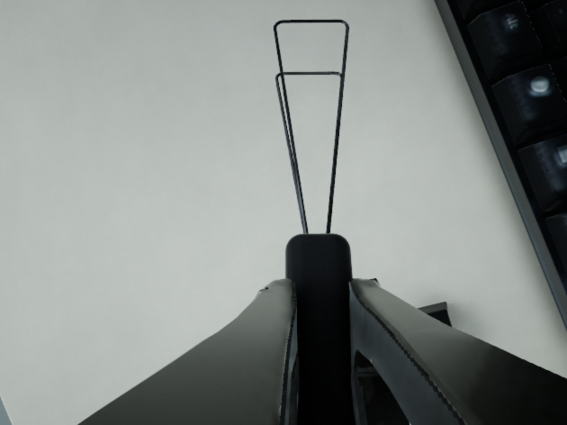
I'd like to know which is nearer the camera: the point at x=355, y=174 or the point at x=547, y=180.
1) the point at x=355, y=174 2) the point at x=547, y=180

2) the point at x=547, y=180

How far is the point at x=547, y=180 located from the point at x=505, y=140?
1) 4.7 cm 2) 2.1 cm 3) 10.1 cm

2) 2.1 cm

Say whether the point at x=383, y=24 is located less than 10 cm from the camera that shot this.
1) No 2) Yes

1) No

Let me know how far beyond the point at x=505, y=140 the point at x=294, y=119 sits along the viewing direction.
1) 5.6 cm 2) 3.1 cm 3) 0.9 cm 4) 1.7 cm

2) 3.1 cm

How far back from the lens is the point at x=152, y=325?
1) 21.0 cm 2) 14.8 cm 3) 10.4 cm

1) 21.0 cm

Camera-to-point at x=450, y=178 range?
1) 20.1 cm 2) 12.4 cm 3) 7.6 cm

1) 20.1 cm

